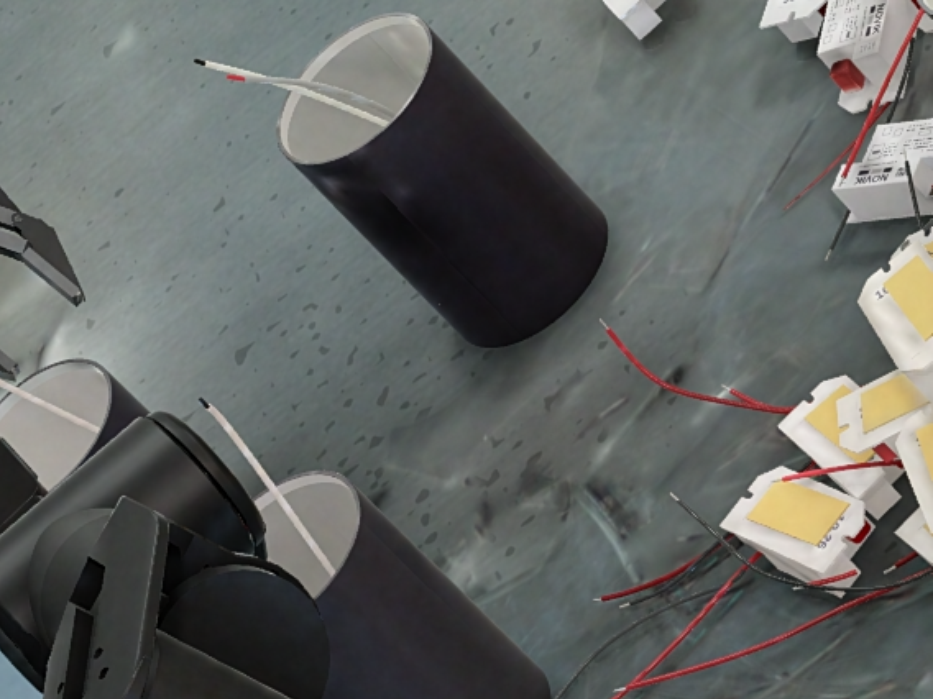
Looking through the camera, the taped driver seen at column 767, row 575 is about 292 centimeters away.
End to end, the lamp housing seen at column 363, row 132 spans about 20 centimeters.
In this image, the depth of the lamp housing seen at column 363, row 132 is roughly 323 centimeters.
